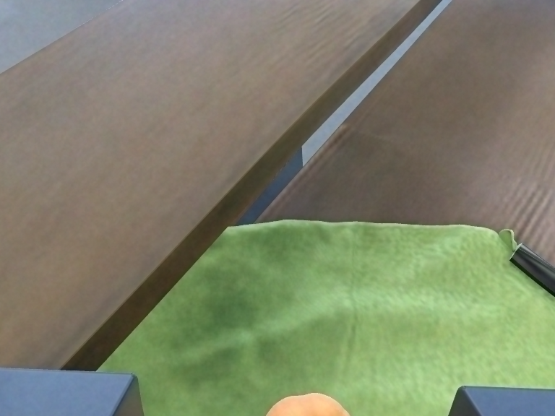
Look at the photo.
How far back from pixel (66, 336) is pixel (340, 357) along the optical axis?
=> 4.4 in more distance.
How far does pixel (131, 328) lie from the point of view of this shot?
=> 5.0 in or so.
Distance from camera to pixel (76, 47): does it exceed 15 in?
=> no
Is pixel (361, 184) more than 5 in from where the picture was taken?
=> yes
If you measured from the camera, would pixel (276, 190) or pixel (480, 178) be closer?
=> It's pixel (480, 178).
